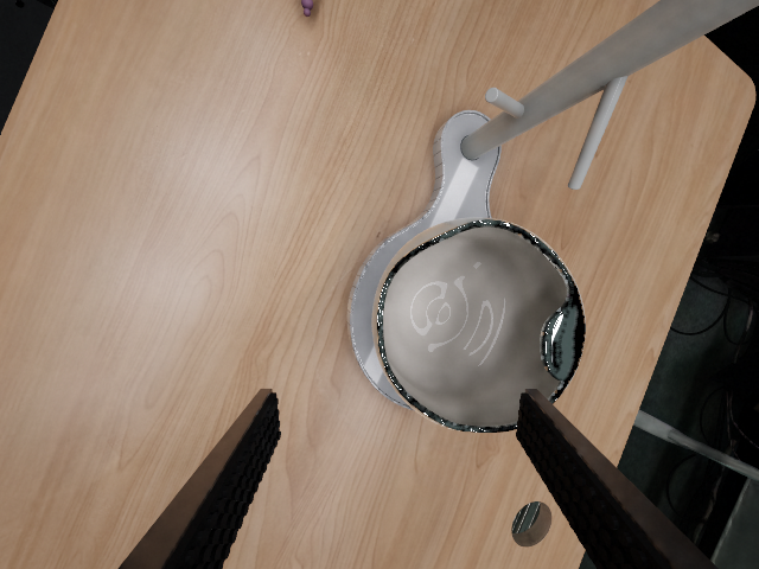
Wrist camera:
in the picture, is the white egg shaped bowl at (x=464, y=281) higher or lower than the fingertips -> In the picture, the white egg shaped bowl at (x=464, y=281) appears higher than the fingertips.
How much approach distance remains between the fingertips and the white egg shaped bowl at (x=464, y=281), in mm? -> Looks like 127 millimeters.
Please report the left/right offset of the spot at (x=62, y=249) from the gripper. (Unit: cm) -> From here, 21.8 centimeters to the left.
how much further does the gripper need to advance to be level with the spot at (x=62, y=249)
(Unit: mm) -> Still 83 millimeters.
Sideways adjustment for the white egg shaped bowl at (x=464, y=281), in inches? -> 2.5 inches to the right, approximately.
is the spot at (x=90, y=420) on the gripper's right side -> Nope
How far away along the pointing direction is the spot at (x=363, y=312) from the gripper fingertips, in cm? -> 11.3 centimeters.
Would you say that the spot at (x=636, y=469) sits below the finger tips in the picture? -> Yep.
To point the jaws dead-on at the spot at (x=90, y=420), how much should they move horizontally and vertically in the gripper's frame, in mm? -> You'd move 210 millimeters to the left and 64 millimeters down.
